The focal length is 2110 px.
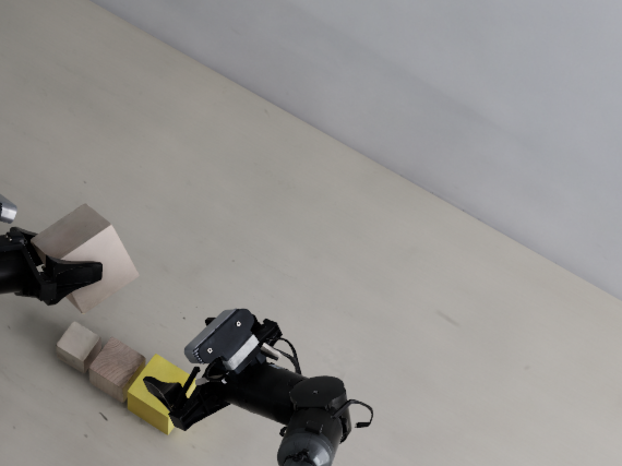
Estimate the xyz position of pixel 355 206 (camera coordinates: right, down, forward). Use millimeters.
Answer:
(56, -33, 2696)

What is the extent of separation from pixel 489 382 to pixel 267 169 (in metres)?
0.40

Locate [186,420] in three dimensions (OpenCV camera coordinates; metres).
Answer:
(-0.136, 0.204, 2.297)

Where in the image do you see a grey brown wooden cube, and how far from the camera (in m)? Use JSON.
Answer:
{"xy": [117, 365], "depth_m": 2.525}

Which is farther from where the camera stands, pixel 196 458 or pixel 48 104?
pixel 48 104

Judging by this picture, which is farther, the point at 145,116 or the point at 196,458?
the point at 145,116

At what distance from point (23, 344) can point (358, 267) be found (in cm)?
42.9

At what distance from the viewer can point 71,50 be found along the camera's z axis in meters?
2.77

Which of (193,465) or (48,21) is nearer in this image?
(193,465)

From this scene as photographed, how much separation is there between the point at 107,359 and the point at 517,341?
512mm

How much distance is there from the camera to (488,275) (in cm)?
266.6

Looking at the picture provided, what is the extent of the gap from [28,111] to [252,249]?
34.6cm

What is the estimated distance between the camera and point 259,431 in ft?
8.38

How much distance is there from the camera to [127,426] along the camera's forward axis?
2546 millimetres

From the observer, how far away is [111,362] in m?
2.53

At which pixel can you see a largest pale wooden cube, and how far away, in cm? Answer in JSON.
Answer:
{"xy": [62, 237], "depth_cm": 245.4}

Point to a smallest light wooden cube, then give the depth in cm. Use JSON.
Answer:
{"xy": [74, 346], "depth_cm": 254.3}

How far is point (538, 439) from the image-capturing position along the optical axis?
257.5 cm

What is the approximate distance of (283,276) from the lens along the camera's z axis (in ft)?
8.68

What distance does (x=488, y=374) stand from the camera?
2.61 m
